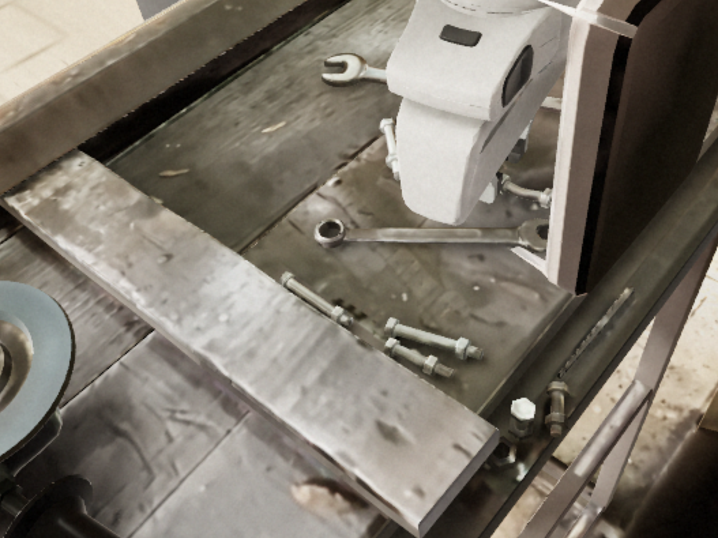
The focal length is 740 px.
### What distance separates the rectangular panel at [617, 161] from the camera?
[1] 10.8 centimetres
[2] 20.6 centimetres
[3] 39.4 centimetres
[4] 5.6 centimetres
2

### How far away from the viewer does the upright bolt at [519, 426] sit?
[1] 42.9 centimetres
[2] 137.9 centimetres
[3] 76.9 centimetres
1

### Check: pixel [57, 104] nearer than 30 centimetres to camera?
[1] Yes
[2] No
2

